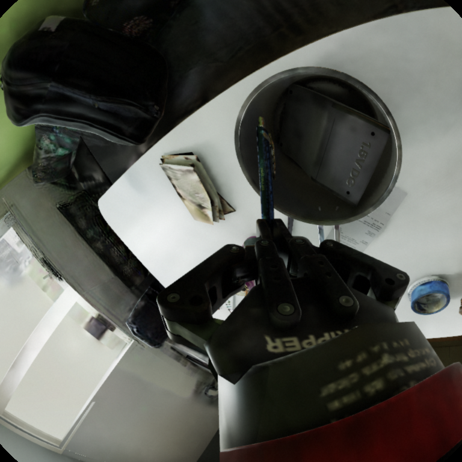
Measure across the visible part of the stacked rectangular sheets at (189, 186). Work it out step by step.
Real span ~ 15.1 cm
Opposite edges: (175, 164), (212, 224)
Span in the image = sqrt((212 - 175)**2 + (224 - 164)**2) = 70 px
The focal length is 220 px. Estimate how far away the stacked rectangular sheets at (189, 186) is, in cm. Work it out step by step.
Depth = focal length * real span / span in the image = 220 * 15.1 / 70 = 47.5 cm
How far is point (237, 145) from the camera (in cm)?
22.3
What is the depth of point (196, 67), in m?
0.458
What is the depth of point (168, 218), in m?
0.598
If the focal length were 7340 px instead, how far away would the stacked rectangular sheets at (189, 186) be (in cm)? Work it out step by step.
Depth = focal length * real span / span in the image = 7340 * 15.1 / 70 = 1583.3 cm
